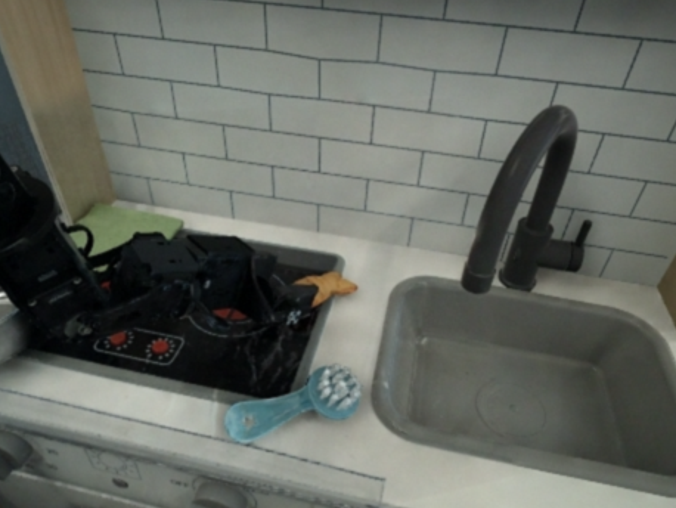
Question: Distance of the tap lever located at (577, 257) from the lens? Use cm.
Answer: 43.5

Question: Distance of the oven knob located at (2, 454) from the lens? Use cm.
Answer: 36.9

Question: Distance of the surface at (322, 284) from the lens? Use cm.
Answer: 42.5

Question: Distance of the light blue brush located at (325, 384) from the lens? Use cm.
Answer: 33.2

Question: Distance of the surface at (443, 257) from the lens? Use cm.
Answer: 50.4

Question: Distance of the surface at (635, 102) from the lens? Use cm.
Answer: 38.6

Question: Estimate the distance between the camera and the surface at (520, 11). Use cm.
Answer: 36.7

